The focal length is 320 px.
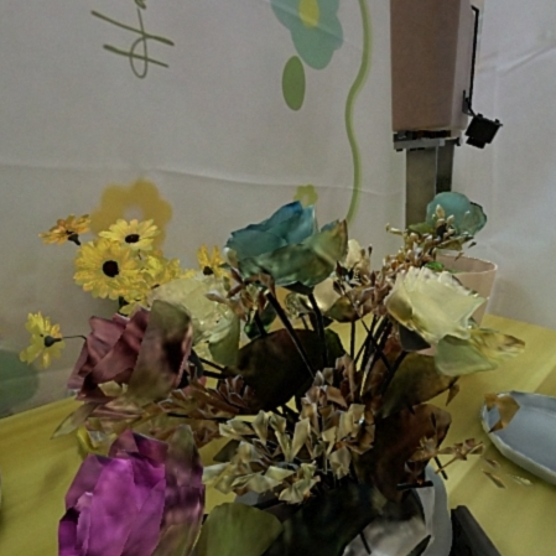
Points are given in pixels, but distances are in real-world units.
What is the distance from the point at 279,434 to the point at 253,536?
0.086 feet

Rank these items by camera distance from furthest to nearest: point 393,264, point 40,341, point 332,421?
point 40,341, point 393,264, point 332,421

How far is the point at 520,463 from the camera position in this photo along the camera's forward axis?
0.23 m

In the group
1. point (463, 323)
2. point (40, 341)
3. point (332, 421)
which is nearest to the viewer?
point (332, 421)

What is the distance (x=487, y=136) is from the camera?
263 mm

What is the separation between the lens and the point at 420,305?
92 mm

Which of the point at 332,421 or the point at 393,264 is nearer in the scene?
the point at 332,421

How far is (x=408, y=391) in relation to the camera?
4.36 inches

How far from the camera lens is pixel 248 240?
0.343 feet

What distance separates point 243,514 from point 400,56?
29.2 centimetres

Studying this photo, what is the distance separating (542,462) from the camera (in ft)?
0.77

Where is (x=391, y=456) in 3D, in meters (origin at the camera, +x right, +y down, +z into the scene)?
(0.042, 0.065, 0.114)

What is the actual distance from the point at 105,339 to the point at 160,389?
2.2 centimetres

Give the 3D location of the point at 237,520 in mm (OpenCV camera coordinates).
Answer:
(-9, 58, 81)

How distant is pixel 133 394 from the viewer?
89 mm

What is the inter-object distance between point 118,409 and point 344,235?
0.274 ft

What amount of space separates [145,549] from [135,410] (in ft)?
0.11

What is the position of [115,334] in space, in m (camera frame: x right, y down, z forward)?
(-0.046, 0.017, 0.101)

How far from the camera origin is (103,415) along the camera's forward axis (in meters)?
0.10

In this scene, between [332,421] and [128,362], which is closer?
[332,421]

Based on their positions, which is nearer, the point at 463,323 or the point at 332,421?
the point at 332,421

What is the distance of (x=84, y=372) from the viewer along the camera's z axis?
0.10m
